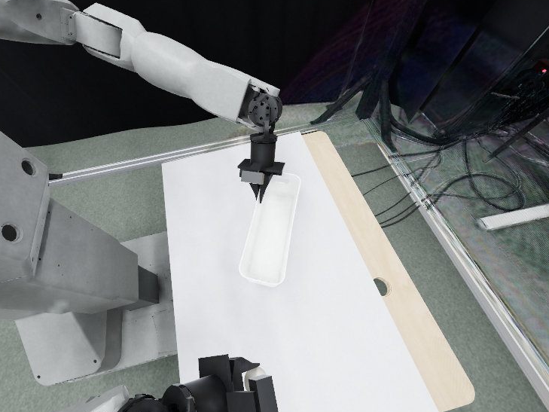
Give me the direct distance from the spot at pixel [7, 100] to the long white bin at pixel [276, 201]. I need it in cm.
The distance from the spot at pixel [7, 100] to the long white bin at pixel [276, 201] is 189 cm.
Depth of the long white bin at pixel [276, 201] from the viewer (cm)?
The camera sees the long white bin at pixel [276, 201] at a depth of 67 cm.
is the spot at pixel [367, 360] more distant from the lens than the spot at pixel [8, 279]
Yes
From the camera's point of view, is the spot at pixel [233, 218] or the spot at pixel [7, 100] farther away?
Of the spot at pixel [7, 100] and the spot at pixel [233, 218], the one farther from the camera is the spot at pixel [7, 100].
